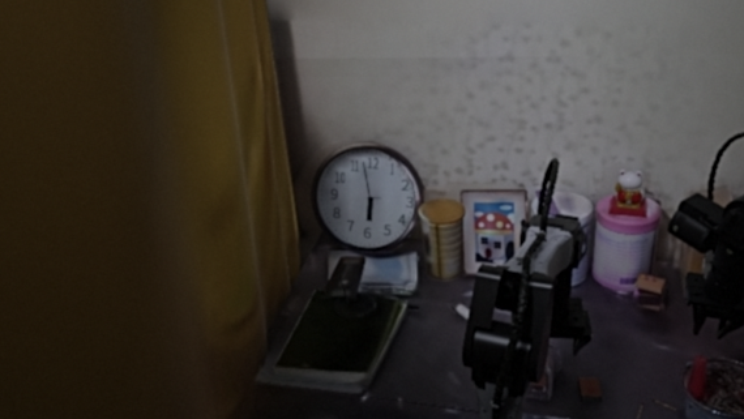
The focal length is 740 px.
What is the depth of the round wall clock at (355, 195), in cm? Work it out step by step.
True span ≈ 27.6 cm
Opposite edges: (310, 194), (424, 197)
Span in pixels = √((424 - 310)² + (197 - 194)²) = 114 px
Distance = focal length · true span / span in pixels = 740 · 27.6 / 114 = 179.2 cm
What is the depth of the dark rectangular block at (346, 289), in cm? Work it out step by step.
True span ≈ 13.1 cm
Opposite edges: (339, 258), (354, 319)
Span in pixels = √((354 - 339)² + (319 - 258)²) = 63 px
Distance = focal length · true span / span in pixels = 740 · 13.1 / 63 = 153.9 cm
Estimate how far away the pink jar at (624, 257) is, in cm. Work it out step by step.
True span ≈ 12.4 cm
Opposite edges: (593, 254), (653, 260)
Span in pixels = √((653 - 593)² + (260 - 254)²) = 60 px
Distance = focal length · true span / span in pixels = 740 · 12.4 / 60 = 152.9 cm
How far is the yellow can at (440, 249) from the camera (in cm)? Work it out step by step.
True span ≈ 8.3 cm
Opposite edges: (424, 249), (461, 249)
Span in pixels = 461 - 424 = 37 px
Distance = focal length · true span / span in pixels = 740 · 8.3 / 37 = 166.0 cm
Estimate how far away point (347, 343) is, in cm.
147.1
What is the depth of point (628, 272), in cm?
158.3
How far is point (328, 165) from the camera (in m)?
1.770
